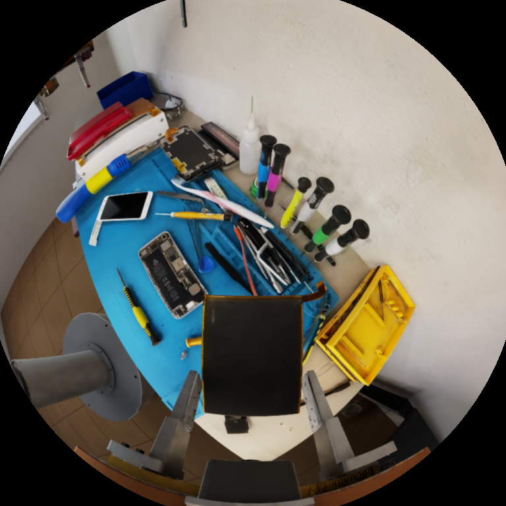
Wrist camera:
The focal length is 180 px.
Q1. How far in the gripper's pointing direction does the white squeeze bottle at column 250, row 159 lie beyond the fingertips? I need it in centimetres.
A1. about 22.9 centimetres

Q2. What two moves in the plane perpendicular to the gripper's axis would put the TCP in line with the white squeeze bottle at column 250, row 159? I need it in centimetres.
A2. left by 0.3 centimetres and up by 18.3 centimetres

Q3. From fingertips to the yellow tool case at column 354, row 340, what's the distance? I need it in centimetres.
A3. about 17.8 centimetres

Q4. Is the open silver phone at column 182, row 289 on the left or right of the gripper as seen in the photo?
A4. left

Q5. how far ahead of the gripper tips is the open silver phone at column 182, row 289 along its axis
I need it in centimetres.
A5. about 13.9 centimetres

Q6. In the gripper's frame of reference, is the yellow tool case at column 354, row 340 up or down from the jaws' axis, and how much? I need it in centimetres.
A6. down by 6.1 centimetres

